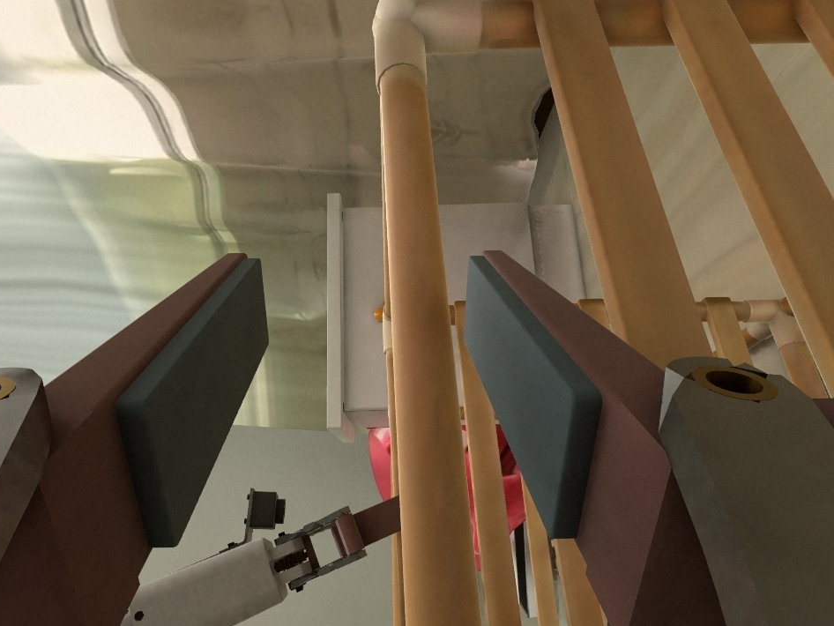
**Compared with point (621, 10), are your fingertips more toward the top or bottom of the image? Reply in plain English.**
The fingertips are closer to the bottom edge than point (621, 10).

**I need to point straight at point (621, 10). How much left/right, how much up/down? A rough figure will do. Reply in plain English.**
10 cm to the right and 8 cm up should do it.

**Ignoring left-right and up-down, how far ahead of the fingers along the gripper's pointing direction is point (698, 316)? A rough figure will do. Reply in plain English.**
I'd say 2 cm.

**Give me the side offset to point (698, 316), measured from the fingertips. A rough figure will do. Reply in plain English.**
Just about 9 cm to the right.

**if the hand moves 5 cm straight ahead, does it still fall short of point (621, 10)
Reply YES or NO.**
YES

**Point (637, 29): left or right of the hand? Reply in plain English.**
Right, as far as I can tell.

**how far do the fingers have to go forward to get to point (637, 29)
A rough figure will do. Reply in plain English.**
I'd say 13 cm.

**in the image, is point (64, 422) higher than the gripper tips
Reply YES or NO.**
NO.

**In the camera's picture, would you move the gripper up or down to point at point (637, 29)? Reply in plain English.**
Shift up.

